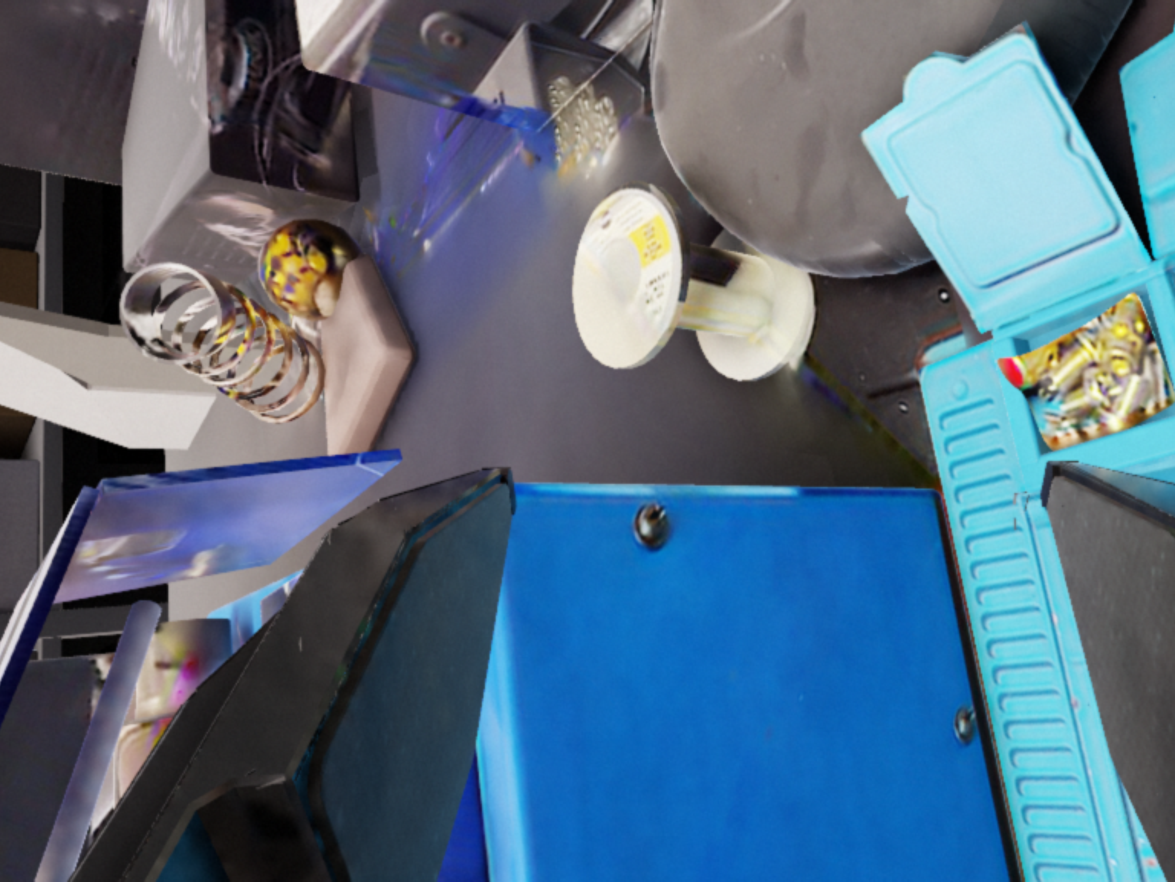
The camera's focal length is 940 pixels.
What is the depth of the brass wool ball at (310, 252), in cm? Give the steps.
Actual size ≈ 5.5 cm
Edge pixels: (283, 309), (325, 222)
Size in the image = √((325 − 283)² + (309 − 222)²) = 97 px
Distance = focal length × actual size / size in the image = 940 × 5.5 / 97 = 53.3 cm
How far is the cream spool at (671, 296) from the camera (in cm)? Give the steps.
Actual size ≈ 7.3 cm
Edge pixels: (580, 245), (786, 362)
Size in the image = √((786 − 580)² + (362 − 245)²) = 237 px
Distance = focal length × actual size / size in the image = 940 × 7.3 / 237 = 29.0 cm
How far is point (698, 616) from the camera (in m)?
0.184
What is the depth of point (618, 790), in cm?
16.3
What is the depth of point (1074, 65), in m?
0.207
